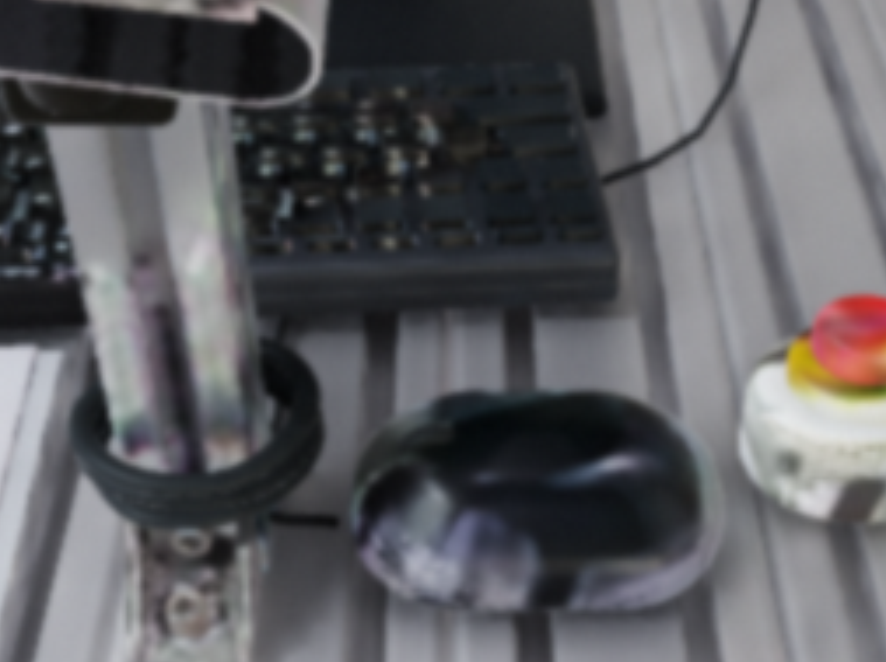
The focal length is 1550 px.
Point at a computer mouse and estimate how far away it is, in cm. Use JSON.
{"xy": [604, 499], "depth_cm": 35.6}
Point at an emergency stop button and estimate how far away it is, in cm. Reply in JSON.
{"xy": [877, 387], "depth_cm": 38.1}
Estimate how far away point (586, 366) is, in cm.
43.8
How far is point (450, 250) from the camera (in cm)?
44.1
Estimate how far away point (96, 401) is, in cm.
35.7
